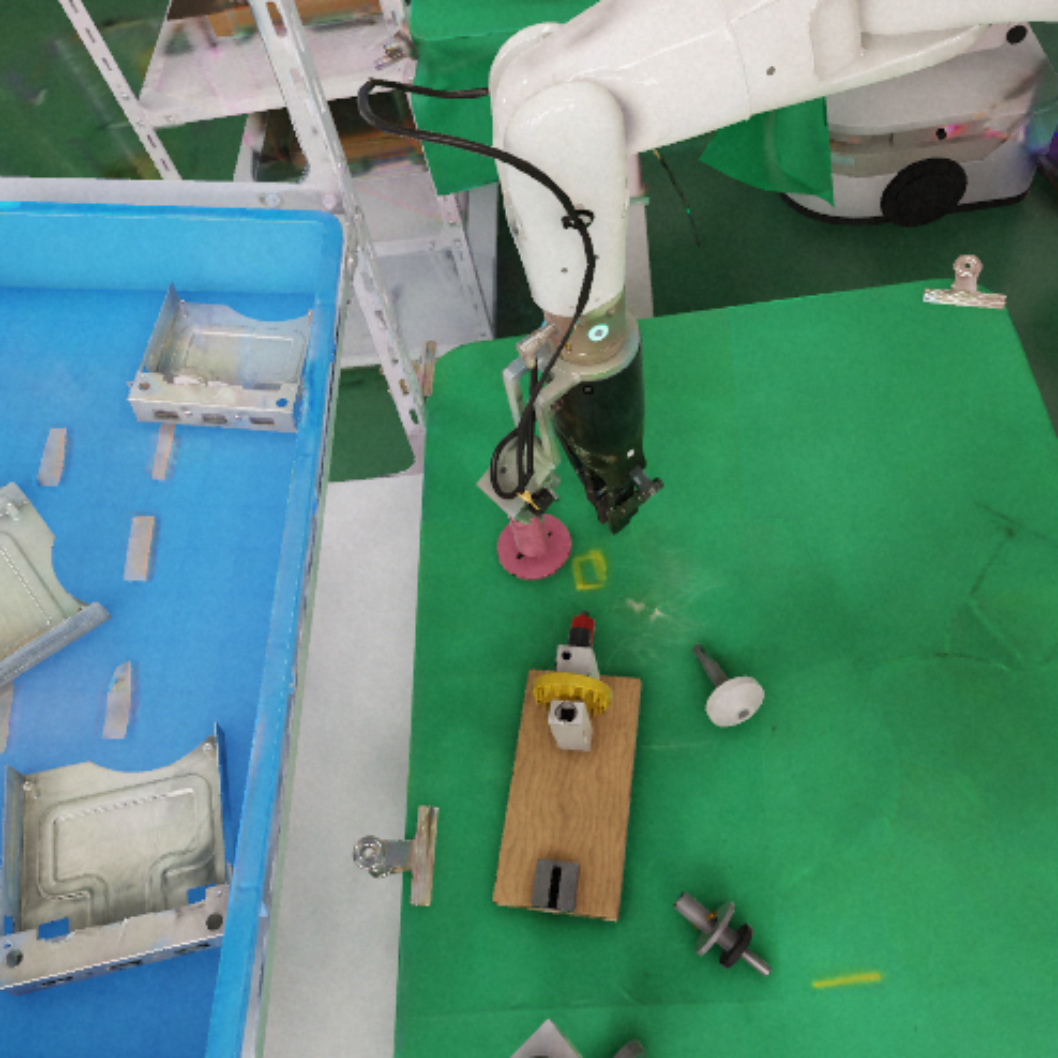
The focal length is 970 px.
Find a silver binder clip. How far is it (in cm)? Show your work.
Pixel: (397, 859)
Endpoints: (353, 850), (434, 856)
Apparent size = √((434 - 353)² + (856 - 850)²) = 81 px
True size ≈ 6.5 cm
Depth = focal length × true size / apparent size = 970 × 6.5 / 81 = 77.8 cm
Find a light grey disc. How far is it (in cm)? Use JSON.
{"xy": [737, 703], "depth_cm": 76.1}
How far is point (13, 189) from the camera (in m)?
0.78
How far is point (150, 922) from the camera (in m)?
0.48
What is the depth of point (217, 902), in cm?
48.8
